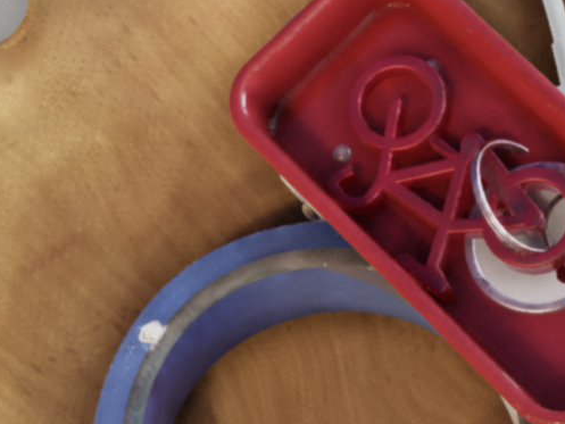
Query: At what distance from the camera does the white key tag @ (561, 294) appear (millimeters)?
Result: Depth: 435mm.
Query: At what distance from the camera does the red cart @ (296, 118) appear (millimeters)?
Result: Depth: 460mm.
Query: At what distance from the camera does the keychain @ (543, 259) appear (millimeters)?
Result: Depth: 431mm.
Query: At what distance from the camera does the spot at pixel (417, 383) appear (millimeters)?
Result: Depth: 468mm.
Query: At what distance from the camera does the spot at pixel (390, 398) appear (millimeters)?
Result: Depth: 468mm.
Query: At what distance from the camera does the spot at pixel (285, 399) appear (millimeters)?
Result: Depth: 471mm.
Query: Report the depth value at the spot at pixel (158, 130). Use millimeters.
Result: Estimated at 476mm.
